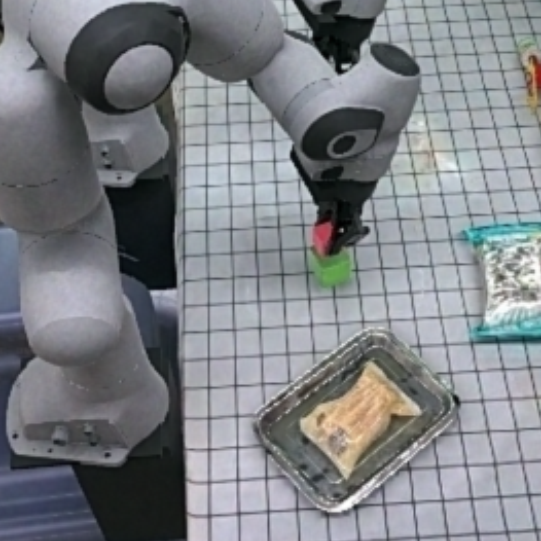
**how wide would u say the metal tray is
Roughly is fine.**
I'd say 25 cm.

**Along the viewing direction, how far away is the metal tray? Roughly is fine.**
That's 141 cm.

**what depth is the green cube at column 342, row 262 at
Roughly is fine.**
Roughly 148 cm.

**how far the metal tray at column 414, row 377 from the green cube at column 342, row 262
Roughly is fine.**
Roughly 20 cm in a straight line.

